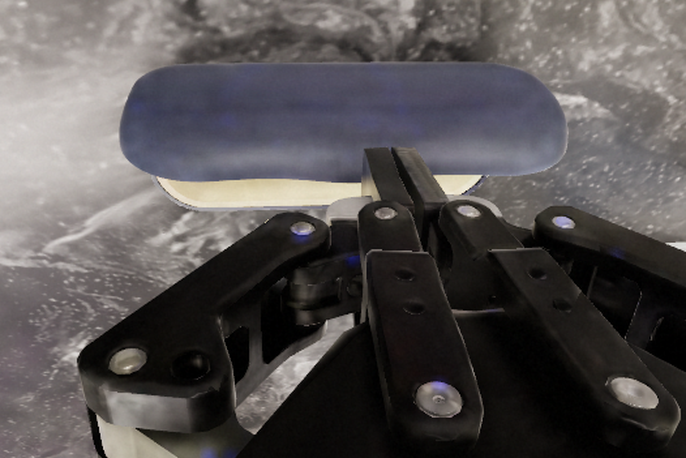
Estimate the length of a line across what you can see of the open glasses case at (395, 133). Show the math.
Physical span ≈ 14.6 cm
Edges: (118, 138), (567, 131)
Span in pixels = √((567 - 118)² + (138 - 131)²) = 449 px
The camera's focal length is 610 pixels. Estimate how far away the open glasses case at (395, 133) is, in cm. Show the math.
Distance from the camera = focal length × physical span / span in pixels = 610 × 14.6 / 449 = 19.8 cm
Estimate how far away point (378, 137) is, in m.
0.194
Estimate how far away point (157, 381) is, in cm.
8.6
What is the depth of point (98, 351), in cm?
9.2
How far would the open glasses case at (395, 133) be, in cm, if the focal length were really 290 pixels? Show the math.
Distance from the camera = focal length × physical span / span in pixels = 290 × 14.6 / 449 = 9.4 cm
